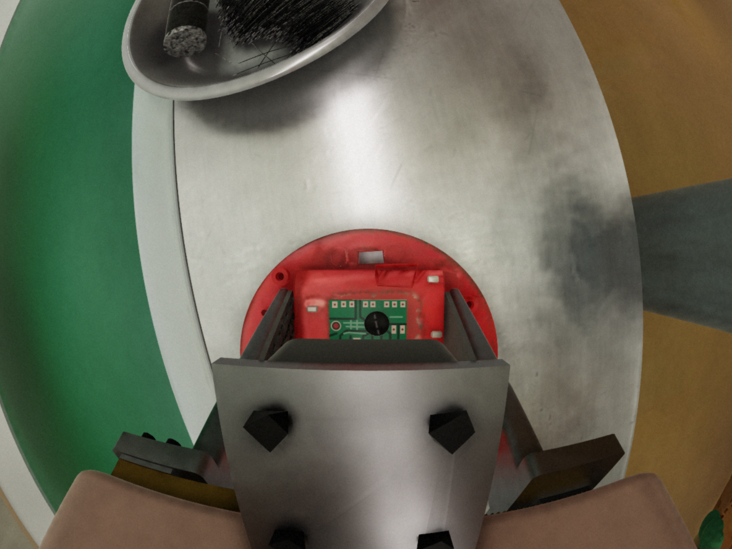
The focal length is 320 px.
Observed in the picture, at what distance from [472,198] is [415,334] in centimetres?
8.7

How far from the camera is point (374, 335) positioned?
131mm

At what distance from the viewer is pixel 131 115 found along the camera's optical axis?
183mm

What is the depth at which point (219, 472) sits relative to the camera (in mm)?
61

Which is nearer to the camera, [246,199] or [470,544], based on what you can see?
[470,544]

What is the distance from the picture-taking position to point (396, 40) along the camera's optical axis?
0.167m

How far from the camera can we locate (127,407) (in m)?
0.198

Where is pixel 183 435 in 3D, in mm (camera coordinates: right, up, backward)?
(-138, -120, -196)

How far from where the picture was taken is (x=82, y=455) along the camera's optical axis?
0.688 feet

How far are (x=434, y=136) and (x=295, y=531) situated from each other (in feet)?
0.606

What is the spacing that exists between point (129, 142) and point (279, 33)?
135 mm

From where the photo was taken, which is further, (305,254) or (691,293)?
(691,293)

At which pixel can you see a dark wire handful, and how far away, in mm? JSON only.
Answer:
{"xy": [279, 10], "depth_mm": 161}

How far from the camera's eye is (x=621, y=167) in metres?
0.163

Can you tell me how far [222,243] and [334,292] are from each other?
9.1 cm

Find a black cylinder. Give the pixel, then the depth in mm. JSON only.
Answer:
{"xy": [194, 22], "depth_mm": 146}

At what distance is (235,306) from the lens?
0.601 ft

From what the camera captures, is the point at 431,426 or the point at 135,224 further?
the point at 135,224

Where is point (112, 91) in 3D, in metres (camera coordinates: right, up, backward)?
(-0.214, 0.155, -0.182)
